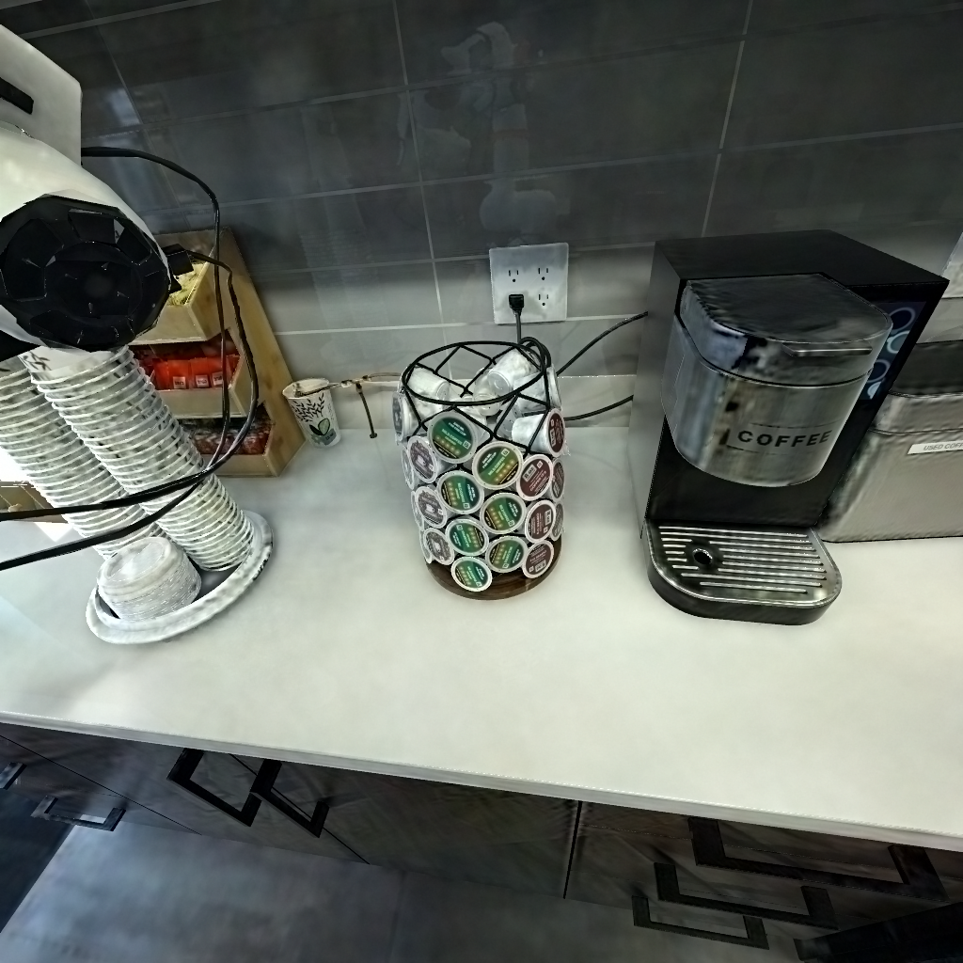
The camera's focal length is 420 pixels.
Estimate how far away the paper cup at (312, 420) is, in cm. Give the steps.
True size ≈ 13.9 cm
Edges: (303, 378), (318, 448)
Apparent size = √((318 - 303)² + (448 - 378)²) = 72 px
Depth = focal length × true size / apparent size = 420 × 13.9 / 72 = 81.1 cm
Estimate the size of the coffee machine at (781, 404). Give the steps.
True size ≈ 34.7 cm
Edges: (765, 523), (806, 230)
Apparent size = √((806 - 765)² + (523 - 230)²) = 296 px
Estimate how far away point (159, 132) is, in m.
0.616
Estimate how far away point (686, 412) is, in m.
0.385
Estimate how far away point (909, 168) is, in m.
0.531
